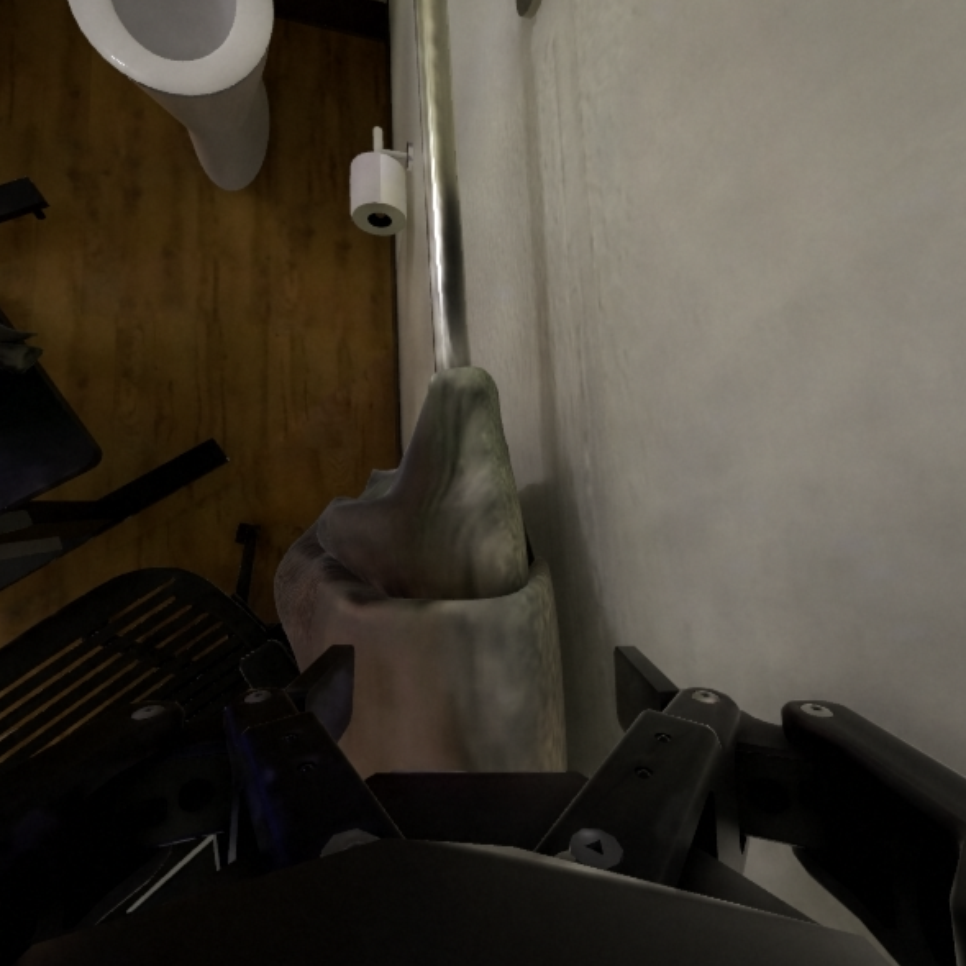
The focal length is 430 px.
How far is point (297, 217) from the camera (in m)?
1.309
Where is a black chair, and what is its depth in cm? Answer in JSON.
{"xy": [259, 661], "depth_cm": 52.3}
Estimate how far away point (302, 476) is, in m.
1.231
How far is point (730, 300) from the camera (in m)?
0.139
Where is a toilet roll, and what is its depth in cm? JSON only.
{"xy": [376, 177], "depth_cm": 81.7}
